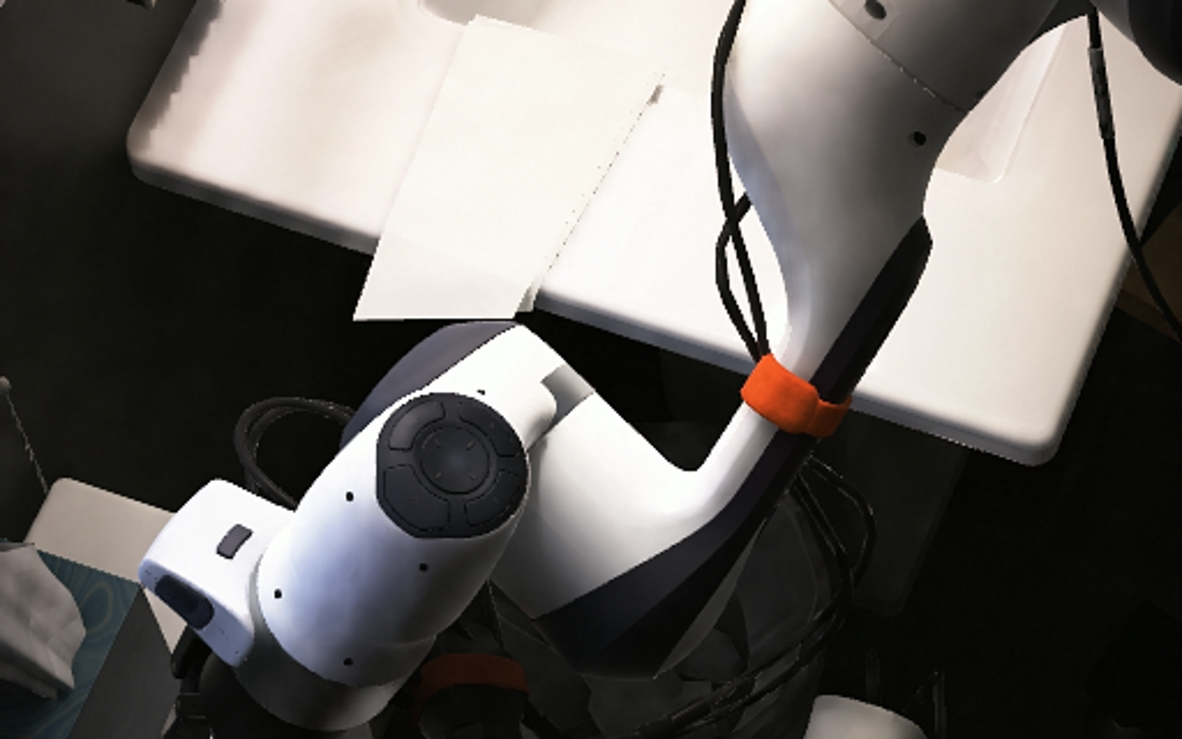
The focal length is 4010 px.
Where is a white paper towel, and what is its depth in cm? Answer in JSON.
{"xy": [534, 114], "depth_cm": 224.2}
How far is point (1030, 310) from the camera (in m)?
2.165
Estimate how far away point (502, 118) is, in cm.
224.2
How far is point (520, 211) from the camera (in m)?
2.217
